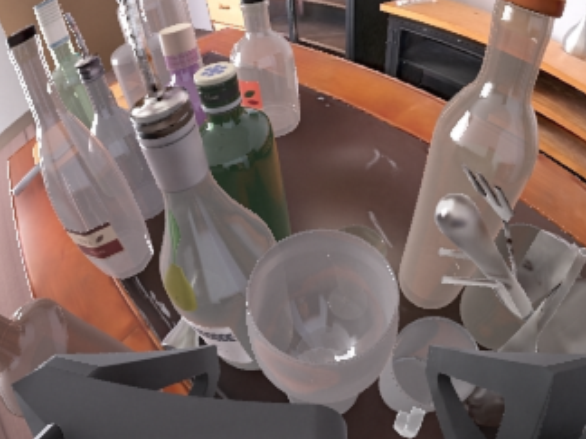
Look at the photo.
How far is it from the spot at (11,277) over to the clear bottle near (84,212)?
About 1.544 m apart.
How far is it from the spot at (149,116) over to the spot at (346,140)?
About 0.413 m apart.
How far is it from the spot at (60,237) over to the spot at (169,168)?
About 0.425 m apart.
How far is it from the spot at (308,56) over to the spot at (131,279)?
About 0.594 m apart.
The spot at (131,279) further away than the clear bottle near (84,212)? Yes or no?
Yes.
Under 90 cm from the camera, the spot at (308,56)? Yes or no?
Yes.
